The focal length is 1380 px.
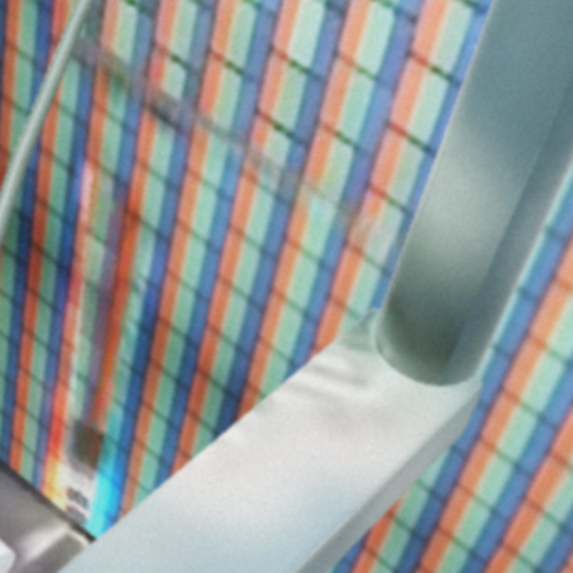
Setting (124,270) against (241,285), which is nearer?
(241,285)

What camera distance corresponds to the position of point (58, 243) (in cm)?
98.8

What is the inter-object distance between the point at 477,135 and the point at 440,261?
0.040 meters

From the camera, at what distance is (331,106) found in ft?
2.488

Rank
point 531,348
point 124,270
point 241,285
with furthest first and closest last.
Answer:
point 124,270 → point 241,285 → point 531,348

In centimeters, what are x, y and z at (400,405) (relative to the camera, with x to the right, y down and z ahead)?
(3.1, 3.2, 37.2)

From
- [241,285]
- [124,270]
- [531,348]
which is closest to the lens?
[531,348]

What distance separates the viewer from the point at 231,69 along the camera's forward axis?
0.793m

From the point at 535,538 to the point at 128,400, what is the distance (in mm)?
342

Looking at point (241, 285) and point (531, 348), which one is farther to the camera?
point (241, 285)

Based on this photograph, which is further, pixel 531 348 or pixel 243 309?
pixel 243 309

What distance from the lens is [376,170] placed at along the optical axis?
761 millimetres

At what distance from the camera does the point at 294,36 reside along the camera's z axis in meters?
0.750

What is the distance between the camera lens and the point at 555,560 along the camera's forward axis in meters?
0.824

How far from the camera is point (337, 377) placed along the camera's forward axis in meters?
0.375

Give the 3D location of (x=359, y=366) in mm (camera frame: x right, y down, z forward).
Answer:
(20, 22, 379)

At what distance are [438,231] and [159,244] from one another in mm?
582

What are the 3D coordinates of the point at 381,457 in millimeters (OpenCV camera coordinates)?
(25, 44, 358)

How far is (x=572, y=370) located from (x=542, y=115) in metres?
0.448

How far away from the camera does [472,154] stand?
32.8 centimetres

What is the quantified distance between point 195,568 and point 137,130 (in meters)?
0.577

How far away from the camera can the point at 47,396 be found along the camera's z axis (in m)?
1.101

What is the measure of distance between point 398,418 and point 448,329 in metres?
0.027
